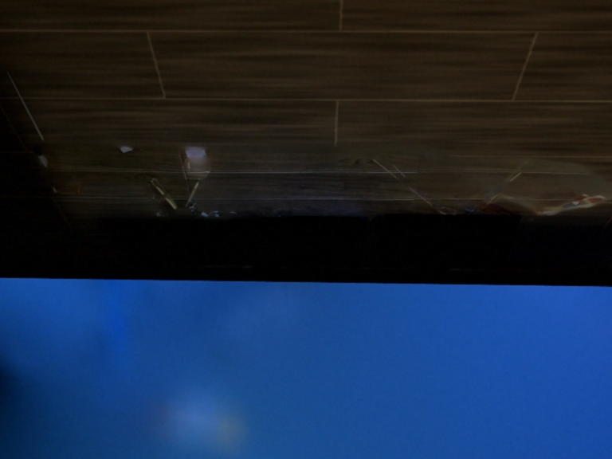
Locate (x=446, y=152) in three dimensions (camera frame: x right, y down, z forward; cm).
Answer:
(40.3, -22.1, 158.2)

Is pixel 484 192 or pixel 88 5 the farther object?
pixel 484 192

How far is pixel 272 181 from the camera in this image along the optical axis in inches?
66.81

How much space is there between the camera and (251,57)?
134.6 centimetres

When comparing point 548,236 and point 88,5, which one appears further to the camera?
point 548,236

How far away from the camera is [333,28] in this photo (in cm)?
127.7

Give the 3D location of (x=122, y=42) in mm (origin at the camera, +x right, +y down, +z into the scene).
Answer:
(-440, -448, 1322)

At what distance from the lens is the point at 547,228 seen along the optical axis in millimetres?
1847

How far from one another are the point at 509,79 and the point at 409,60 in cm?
26.1

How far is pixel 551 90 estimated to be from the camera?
55.14 inches

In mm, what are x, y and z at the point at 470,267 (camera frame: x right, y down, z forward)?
(609, 140, 2043)

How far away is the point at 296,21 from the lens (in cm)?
126.5

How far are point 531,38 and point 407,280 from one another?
3.419ft

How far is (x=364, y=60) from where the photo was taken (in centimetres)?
134.3

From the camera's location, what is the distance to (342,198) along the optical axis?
175.1cm

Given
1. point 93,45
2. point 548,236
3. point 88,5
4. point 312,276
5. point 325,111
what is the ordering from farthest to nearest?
1. point 312,276
2. point 548,236
3. point 325,111
4. point 93,45
5. point 88,5

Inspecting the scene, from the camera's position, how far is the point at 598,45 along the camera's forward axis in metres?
1.30

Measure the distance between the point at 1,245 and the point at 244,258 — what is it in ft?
2.89

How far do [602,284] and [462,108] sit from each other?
3.557ft

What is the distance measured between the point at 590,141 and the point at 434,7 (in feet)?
2.10

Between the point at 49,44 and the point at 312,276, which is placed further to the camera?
the point at 312,276

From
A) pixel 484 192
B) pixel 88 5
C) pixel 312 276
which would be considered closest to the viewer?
pixel 88 5

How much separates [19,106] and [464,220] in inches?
53.87
